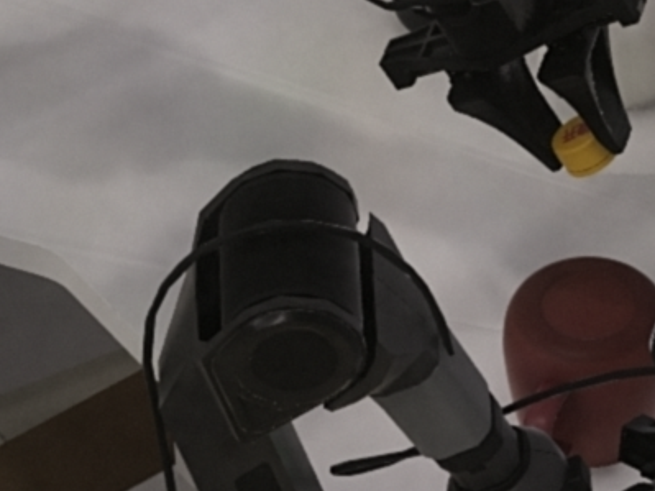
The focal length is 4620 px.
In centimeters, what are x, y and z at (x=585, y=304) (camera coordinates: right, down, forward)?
(13.8, 3.2, 248.2)

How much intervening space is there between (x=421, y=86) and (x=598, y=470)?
32.5cm

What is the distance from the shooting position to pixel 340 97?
8.970 feet

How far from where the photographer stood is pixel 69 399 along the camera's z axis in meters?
3.535

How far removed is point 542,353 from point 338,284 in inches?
20.38

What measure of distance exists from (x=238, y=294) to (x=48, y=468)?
5.067ft

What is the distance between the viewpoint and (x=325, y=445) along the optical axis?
8.319 ft

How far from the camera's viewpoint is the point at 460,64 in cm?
228.8

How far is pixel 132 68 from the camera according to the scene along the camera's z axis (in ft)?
9.055

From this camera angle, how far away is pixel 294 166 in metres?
1.996

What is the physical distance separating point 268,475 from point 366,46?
2.477 feet

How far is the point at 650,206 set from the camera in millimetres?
2658

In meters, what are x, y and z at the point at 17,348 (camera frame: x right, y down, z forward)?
(-0.233, 0.078, 3.477)

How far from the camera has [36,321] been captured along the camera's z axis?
3.467 metres

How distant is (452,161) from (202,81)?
6.50 inches

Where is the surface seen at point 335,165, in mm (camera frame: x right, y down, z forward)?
(5, -47, 2693)

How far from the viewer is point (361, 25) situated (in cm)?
277.9

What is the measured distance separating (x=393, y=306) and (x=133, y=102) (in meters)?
0.771
